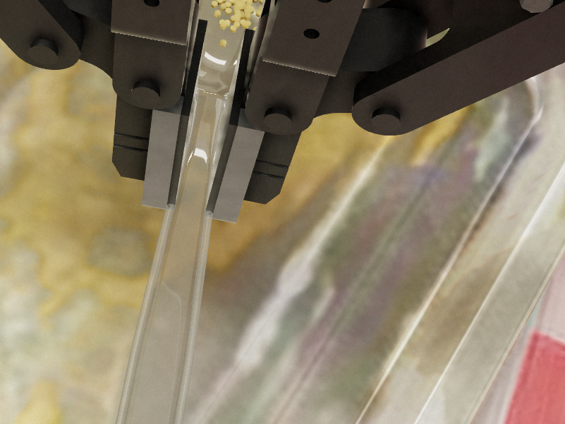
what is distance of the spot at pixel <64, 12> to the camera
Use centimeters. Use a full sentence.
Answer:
From the viewpoint of this photo, the spot at pixel <64, 12> is 22.5 cm away.
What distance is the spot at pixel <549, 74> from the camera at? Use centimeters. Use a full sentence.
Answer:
Measured from the camera, the spot at pixel <549, 74> is 35.2 cm away.
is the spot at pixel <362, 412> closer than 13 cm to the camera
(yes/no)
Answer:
no
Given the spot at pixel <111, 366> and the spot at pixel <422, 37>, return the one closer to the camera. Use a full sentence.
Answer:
Out of the spot at pixel <111, 366> and the spot at pixel <422, 37>, closest to the camera is the spot at pixel <422, 37>.
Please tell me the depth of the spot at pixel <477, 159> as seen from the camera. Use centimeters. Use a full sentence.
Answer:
The range from the camera to the spot at pixel <477, 159> is 34.1 cm.
